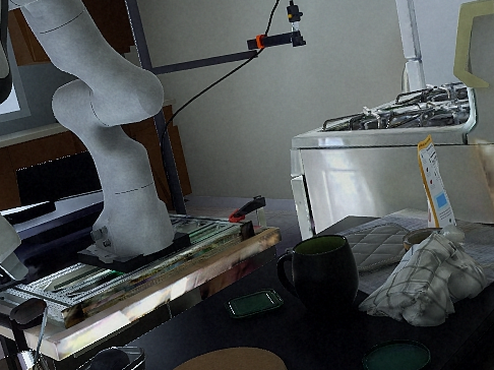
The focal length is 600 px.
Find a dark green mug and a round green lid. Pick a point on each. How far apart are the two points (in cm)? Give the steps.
Dark green mug: at (326, 285), depth ≈ 91.5 cm
Round green lid: at (404, 362), depth ≈ 77.1 cm
Difference across the image ≈ 11.3 cm
Depth difference = 91.5 - 77.1 = 14.4 cm
Distance = sqrt(difference across the image^2 + depth difference^2) = sqrt(11.3^2 + 14.4^2) = 18.3 cm
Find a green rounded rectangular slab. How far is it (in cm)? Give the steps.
Pixel: (270, 298)
Edge pixels: (227, 311), (279, 296)
Size in the image = sqrt((279 - 227)^2 + (311 - 296)^2) = 54 px
Physical size ≈ 9.2 cm
Distance = focal length * physical size / size in the image = 600 * 9.2 / 54 = 102.2 cm
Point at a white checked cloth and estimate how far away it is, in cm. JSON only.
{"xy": [404, 293], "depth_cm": 86.8}
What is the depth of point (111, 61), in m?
1.194
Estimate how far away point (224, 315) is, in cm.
102.2
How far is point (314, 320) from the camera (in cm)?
93.9
